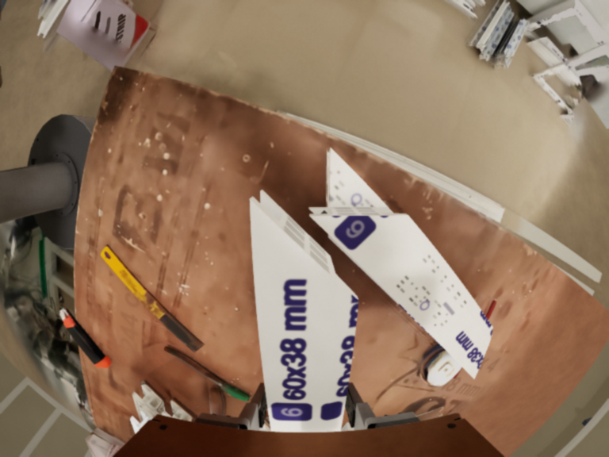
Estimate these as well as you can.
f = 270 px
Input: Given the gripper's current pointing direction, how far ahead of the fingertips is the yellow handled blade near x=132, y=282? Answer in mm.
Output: About 109 mm, forward only.
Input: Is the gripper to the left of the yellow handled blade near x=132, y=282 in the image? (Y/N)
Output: N.
